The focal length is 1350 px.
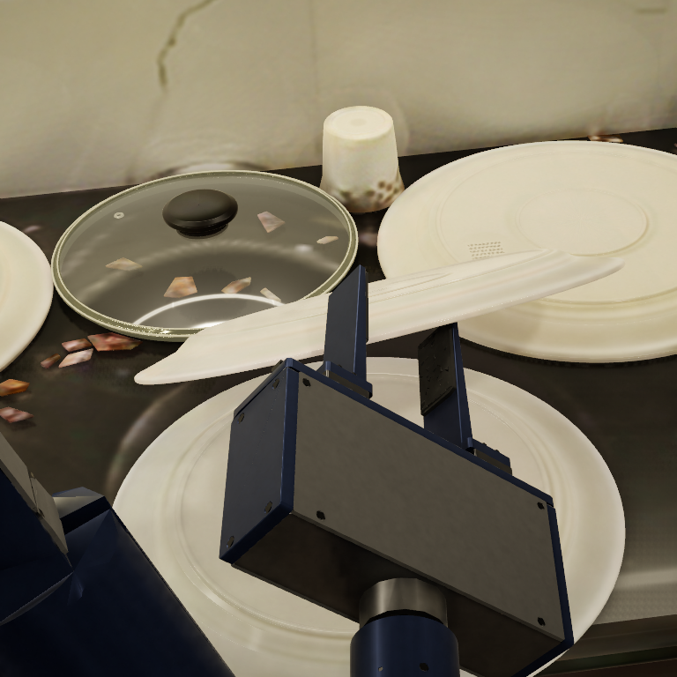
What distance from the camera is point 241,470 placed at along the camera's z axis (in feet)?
1.842

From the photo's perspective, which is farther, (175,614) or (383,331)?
(383,331)

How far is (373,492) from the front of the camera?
556 mm

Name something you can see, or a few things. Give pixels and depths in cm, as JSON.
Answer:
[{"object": "glass lid", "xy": [152, 242], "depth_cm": 102.1}, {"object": "white plate", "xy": [386, 302], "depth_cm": 71.1}, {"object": "small white cup", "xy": [362, 189], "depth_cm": 108.4}]

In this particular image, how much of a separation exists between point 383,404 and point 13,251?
1.182 feet

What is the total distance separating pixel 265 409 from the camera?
1.870ft

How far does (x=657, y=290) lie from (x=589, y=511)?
223 mm

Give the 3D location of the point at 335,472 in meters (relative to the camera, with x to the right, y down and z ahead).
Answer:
(-0.001, 0.054, 0.549)

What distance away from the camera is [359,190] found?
1085mm

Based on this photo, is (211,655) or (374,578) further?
(374,578)

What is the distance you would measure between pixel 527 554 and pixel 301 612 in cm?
17.3

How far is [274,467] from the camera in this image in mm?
536

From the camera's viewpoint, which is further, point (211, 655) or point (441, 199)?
point (441, 199)

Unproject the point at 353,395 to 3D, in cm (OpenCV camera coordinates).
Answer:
(0.6, 2.5, 58.8)

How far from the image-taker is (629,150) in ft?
3.721

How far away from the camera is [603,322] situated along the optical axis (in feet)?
3.060

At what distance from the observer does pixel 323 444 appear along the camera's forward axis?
55.4cm

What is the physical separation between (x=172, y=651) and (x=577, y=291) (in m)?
0.612
